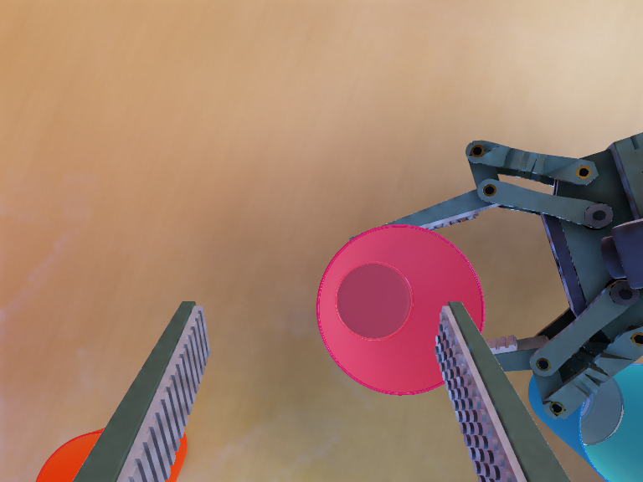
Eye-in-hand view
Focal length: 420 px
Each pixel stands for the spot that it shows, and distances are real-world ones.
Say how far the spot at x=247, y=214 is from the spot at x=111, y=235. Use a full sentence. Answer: The segment joining the spot at x=247, y=214 and the spot at x=111, y=235 has a length of 112 mm.
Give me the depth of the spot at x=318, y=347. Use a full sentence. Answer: The distance between the lens and the spot at x=318, y=347 is 336 mm.
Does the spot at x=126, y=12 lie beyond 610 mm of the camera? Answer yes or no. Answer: No.
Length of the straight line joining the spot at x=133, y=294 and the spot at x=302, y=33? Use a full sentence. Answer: The 3D distance between the spot at x=133, y=294 and the spot at x=302, y=33 comes to 265 mm.
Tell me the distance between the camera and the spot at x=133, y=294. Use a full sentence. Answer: The spot at x=133, y=294 lies at roughly 338 mm from the camera.
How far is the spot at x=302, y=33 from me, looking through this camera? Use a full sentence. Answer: Seen from the camera, the spot at x=302, y=33 lies at a depth of 365 mm.
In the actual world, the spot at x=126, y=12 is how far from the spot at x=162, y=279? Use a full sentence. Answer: distance from the spot at x=126, y=12 to the spot at x=162, y=279 is roughly 236 mm
